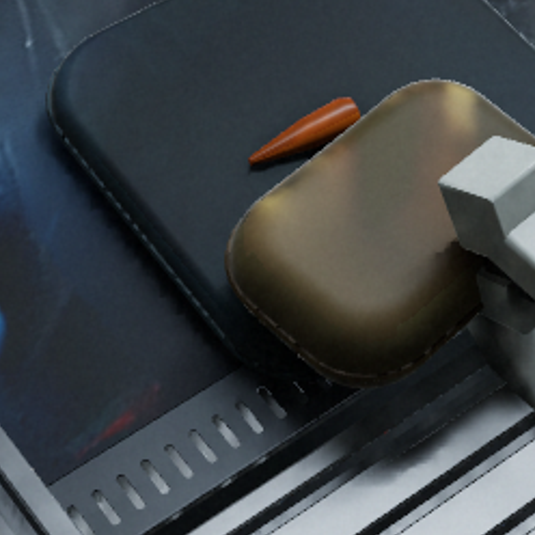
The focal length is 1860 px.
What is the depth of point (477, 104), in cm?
76.4
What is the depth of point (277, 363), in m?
0.744
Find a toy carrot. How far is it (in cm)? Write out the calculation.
Pixel: (300, 136)
Edges: (250, 165), (355, 107)
Size in pixels = √((355 − 250)² + (165 − 107)²) = 120 px
True size ≈ 5.1 cm
Depth = focal length × true size ÷ size in pixels = 1860 × 5.1 ÷ 120 = 79.0 cm
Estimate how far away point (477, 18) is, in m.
0.869
